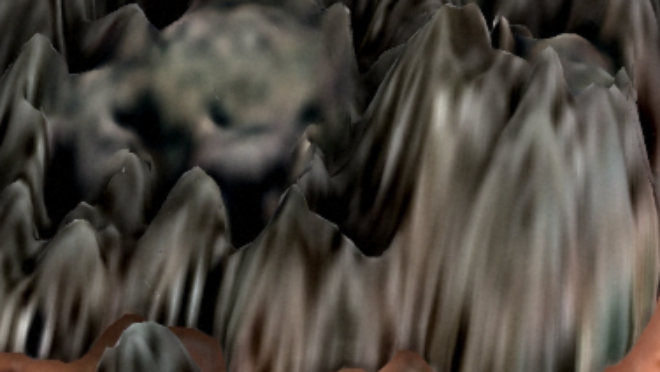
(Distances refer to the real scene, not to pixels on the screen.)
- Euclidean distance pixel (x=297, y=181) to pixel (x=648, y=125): 0.049 m
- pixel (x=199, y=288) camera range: 0.355 m
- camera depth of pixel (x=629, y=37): 0.361 m
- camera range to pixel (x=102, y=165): 0.360 m
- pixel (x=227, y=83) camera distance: 0.364 m
